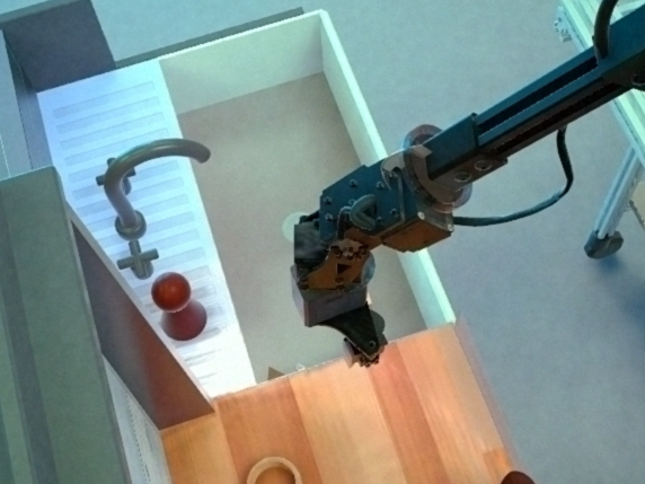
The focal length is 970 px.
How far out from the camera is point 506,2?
1.599 meters

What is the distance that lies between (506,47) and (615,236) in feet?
1.264

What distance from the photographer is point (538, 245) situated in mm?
1402

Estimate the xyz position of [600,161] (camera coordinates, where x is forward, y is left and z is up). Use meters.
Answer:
(1.458, -0.414, 0.119)

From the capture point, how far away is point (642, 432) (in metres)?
1.275

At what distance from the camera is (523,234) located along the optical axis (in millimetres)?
1411

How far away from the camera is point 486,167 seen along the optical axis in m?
0.511

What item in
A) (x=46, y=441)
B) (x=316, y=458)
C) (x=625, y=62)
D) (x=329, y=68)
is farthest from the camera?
(x=329, y=68)

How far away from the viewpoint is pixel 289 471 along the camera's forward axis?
73.1 centimetres

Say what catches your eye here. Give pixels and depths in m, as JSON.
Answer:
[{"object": "wooden ring", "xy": [266, 462], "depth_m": 0.721}]

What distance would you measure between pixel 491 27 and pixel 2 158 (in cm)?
80.5

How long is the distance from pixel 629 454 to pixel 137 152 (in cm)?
82.8

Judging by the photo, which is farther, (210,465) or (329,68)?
(329,68)

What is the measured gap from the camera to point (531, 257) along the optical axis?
1.394 m

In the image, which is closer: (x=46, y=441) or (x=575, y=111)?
(x=46, y=441)

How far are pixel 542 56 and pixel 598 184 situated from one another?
24.1cm

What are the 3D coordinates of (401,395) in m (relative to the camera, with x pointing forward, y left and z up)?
(0.755, -0.062, -0.119)

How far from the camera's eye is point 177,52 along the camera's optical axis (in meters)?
0.914
